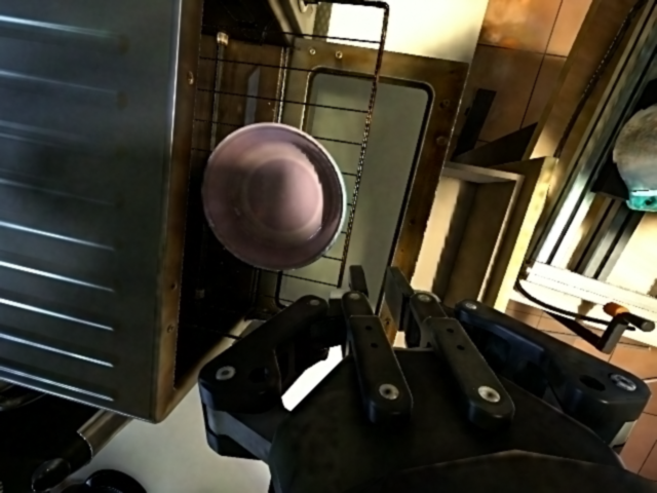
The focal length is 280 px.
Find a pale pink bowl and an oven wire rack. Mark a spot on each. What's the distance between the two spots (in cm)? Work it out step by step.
Pale pink bowl: at (300, 193), depth ≈ 24.8 cm
Oven wire rack: at (353, 206), depth ≈ 25.3 cm
Gap in the image plane ≈ 5.0 cm
Depth gap = 25.3 - 24.8 = 0.5 cm
Total distance = √(gap in the image plane² + depth gap²) = √(5.0² + 0.5²) = 5.0 cm
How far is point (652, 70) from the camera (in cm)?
41.6
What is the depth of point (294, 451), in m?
0.061
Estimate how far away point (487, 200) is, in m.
0.528
